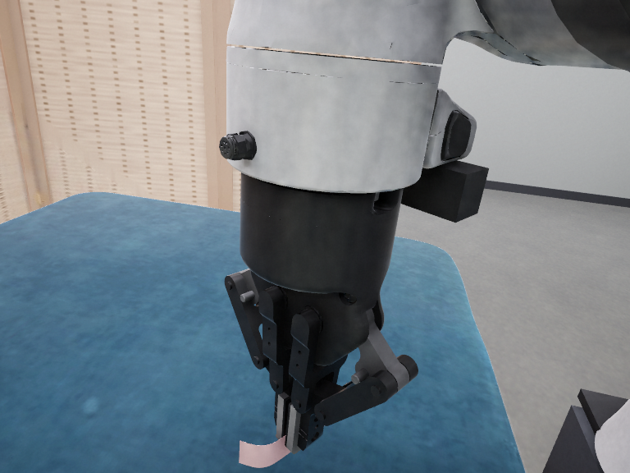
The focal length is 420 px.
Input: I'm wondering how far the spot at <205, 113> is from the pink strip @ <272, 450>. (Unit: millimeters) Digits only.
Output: 964
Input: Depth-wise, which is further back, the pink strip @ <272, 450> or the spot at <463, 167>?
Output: pink strip @ <272, 450>
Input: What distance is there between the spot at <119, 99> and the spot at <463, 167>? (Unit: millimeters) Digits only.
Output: 1055
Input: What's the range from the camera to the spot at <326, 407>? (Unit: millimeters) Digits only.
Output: 215
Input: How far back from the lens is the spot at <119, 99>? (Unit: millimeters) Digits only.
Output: 1053
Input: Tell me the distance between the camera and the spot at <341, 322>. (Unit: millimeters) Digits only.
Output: 194
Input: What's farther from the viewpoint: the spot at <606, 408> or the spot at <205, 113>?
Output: spot at <205, 113>
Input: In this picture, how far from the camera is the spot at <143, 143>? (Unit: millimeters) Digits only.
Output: 1101
